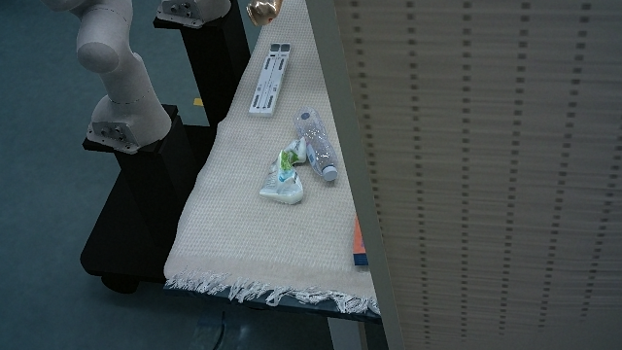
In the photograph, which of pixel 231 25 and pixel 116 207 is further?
pixel 116 207

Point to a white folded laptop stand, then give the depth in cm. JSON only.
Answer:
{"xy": [274, 81], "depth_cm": 225.3}

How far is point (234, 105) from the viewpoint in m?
2.23

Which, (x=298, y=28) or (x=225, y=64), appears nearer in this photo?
(x=298, y=28)

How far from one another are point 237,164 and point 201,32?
585 millimetres

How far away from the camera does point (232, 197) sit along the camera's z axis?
2019 mm

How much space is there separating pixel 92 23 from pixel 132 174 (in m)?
0.51

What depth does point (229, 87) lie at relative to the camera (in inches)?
104.15

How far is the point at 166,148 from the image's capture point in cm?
218.2

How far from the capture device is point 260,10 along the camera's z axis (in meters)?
2.04

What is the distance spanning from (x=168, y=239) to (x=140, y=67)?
62.4 centimetres

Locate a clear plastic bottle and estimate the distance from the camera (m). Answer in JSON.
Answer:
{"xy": [304, 120], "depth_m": 2.072}

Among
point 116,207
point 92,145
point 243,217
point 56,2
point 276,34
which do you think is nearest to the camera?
point 56,2

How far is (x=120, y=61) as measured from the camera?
1.90m

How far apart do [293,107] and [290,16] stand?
0.39 m

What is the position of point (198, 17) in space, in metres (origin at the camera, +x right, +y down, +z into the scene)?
(-0.328, -0.458, 2.455)

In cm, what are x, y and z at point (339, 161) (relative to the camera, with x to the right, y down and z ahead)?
(7.0, -3.2, 205.1)

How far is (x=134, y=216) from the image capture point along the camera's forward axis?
278.4cm

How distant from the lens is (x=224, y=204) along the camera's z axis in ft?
6.59
